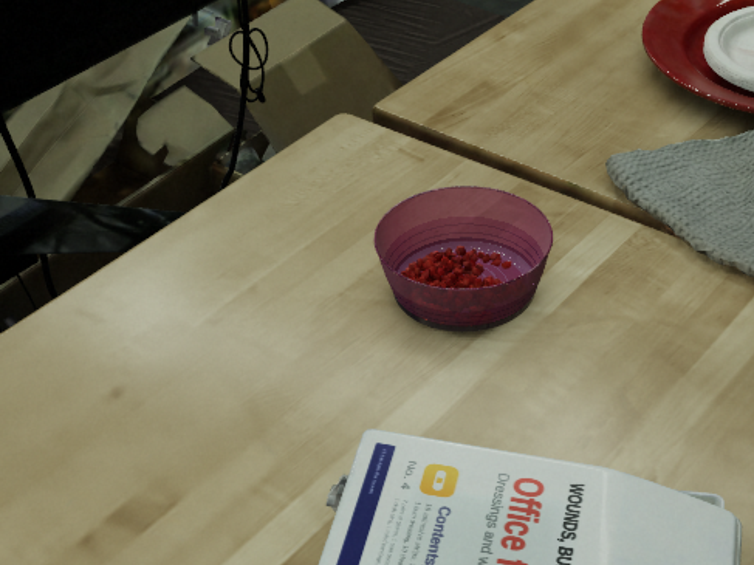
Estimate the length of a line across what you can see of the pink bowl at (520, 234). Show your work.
Real size ≈ 11.3 cm
Edge pixels: (379, 259), (546, 259)
Size in pixels = 546 - 379 = 167 px
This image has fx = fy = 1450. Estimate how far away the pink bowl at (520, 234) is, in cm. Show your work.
Distance = focal length × real size / size in pixels = 1450 × 11.3 / 167 = 98.1 cm
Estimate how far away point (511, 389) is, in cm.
91.2
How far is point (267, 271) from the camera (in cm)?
101.2
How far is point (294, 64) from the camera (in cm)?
260.7
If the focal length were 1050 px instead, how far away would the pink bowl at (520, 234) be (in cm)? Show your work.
Distance = focal length × real size / size in pixels = 1050 × 11.3 / 167 = 71.0 cm
